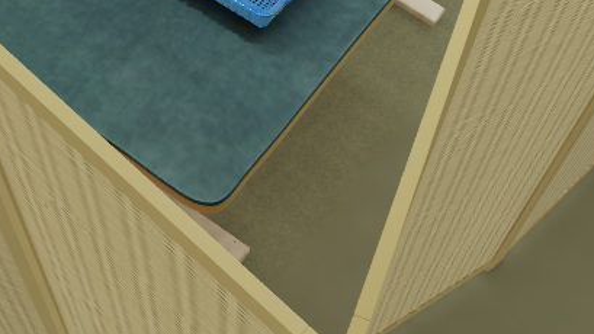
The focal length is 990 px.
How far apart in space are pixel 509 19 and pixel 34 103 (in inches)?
27.04

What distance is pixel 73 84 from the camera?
1972 millimetres

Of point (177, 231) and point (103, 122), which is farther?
point (103, 122)

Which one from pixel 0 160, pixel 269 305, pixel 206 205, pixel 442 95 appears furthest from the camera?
pixel 206 205

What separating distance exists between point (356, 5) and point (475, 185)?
0.488 metres

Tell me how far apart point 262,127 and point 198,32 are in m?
0.258

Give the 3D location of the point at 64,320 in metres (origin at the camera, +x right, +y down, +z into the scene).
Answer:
(-0.404, 0.266, 1.742)

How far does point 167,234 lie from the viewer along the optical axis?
88.6 centimetres

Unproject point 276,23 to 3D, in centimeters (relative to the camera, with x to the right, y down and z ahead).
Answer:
(-4.3, -30.1, 207.0)

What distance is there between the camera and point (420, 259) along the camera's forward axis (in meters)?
2.119

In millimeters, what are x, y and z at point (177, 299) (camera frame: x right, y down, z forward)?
(-123, 138, 1032)

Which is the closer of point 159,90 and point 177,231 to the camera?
point 177,231

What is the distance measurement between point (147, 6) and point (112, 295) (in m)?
0.939

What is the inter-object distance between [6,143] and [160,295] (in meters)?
0.246

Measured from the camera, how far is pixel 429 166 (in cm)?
163.1

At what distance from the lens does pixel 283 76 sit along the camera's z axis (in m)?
2.013

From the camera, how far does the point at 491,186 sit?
6.490 feet

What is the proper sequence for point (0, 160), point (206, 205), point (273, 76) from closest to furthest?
point (0, 160)
point (206, 205)
point (273, 76)

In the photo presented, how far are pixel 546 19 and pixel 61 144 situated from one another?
30.05 inches

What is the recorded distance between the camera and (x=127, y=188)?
2.817 feet

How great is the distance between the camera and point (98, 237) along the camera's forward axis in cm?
110.6

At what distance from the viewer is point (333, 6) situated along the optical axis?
2.101m

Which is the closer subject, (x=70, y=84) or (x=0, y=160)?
(x=0, y=160)
